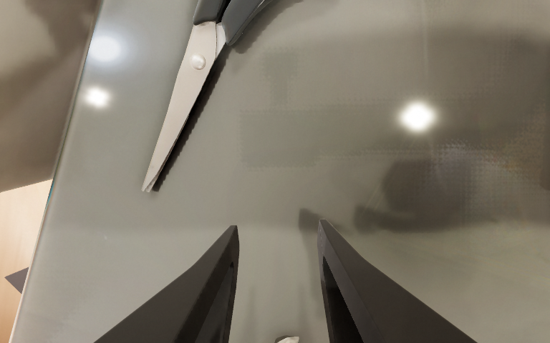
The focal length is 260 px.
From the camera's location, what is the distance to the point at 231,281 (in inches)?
3.92

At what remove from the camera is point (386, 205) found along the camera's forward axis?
0.184 metres

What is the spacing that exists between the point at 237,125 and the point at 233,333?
7.42 inches

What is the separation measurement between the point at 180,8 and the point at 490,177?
220mm

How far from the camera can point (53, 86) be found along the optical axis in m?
0.198

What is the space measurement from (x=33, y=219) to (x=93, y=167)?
1362 millimetres

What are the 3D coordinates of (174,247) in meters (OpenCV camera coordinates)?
(-0.077, 0.059, 0.201)

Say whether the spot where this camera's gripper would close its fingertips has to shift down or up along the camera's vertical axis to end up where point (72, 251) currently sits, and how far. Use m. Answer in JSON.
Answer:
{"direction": "down", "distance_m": 0.036}

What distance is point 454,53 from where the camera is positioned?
0.486 feet

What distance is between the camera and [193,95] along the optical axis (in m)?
0.151

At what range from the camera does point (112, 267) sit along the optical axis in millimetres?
210

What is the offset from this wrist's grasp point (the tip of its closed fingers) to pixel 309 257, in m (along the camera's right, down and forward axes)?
(0.026, 0.040, 0.089)

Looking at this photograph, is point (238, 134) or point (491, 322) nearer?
point (238, 134)

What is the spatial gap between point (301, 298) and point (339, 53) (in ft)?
0.614

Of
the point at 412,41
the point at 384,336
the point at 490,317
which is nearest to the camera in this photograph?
the point at 384,336

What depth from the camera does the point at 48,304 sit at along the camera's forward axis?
0.742ft

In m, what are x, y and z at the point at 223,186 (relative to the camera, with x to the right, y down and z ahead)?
(-0.036, 0.010, 0.181)

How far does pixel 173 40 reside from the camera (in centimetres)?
14.8

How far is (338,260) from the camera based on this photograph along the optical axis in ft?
0.250

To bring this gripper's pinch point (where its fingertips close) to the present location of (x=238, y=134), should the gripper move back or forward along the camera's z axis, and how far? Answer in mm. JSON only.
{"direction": "forward", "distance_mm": 55}

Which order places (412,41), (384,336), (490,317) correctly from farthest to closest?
(490,317)
(412,41)
(384,336)

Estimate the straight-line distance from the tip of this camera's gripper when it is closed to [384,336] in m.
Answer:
0.068

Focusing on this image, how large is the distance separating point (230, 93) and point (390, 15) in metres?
0.098

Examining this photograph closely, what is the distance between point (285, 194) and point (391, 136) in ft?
0.259

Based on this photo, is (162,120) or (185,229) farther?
(185,229)

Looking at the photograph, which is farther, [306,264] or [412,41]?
[306,264]

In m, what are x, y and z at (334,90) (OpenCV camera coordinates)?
(0.036, -0.049, 0.157)
